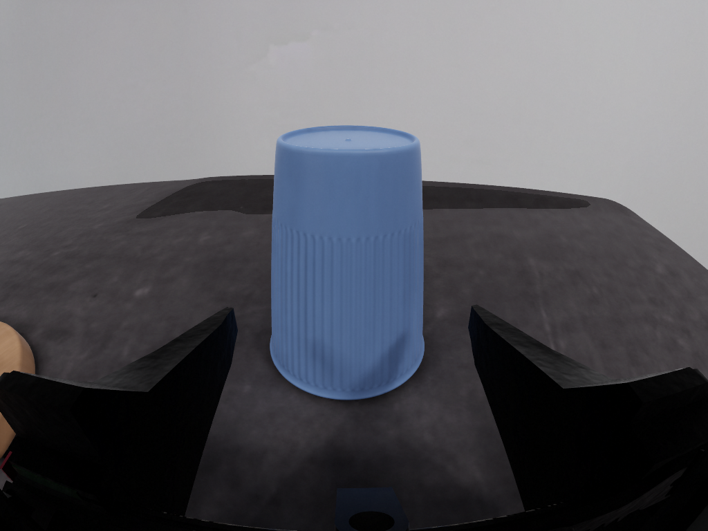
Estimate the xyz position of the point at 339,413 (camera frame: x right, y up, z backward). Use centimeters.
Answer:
(-0.6, -6.8, -15.6)

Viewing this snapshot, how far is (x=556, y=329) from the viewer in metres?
0.208

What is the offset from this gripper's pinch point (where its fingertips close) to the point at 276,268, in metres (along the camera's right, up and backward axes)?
(-0.034, 0.020, -0.024)

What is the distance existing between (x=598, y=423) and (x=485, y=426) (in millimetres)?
96

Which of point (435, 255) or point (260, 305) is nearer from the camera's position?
point (260, 305)

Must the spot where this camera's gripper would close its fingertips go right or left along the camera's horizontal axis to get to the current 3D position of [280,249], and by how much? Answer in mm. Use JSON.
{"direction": "left", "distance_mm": 30}

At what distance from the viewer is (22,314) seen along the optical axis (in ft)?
0.643

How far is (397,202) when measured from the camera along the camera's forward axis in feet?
0.427

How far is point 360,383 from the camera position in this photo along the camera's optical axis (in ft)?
0.521

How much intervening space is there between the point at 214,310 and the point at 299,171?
134mm

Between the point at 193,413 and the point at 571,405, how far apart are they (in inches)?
3.98

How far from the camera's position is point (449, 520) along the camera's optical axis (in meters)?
0.109

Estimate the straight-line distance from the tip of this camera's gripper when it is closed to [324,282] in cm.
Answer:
2.0

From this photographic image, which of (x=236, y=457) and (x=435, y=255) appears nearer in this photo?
(x=236, y=457)

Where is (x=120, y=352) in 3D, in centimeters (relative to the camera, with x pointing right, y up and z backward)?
(-13.7, -5.1, -17.9)

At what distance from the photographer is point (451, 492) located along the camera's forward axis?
120 mm

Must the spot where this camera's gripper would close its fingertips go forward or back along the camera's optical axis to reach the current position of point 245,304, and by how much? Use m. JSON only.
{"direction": "forward", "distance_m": 0.097}

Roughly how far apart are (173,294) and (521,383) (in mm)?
224

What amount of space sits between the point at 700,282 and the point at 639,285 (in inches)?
4.32

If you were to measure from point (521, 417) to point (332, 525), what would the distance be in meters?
0.078

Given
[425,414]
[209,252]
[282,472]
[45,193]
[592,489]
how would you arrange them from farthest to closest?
1. [45,193]
2. [209,252]
3. [425,414]
4. [282,472]
5. [592,489]

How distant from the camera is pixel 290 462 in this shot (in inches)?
5.21

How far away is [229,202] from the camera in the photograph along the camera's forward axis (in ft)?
1.274

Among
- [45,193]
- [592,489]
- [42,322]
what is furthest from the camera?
[45,193]

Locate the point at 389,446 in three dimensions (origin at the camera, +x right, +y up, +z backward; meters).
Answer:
(0.015, -0.077, -0.141)

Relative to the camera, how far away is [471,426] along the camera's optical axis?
0.487 feet
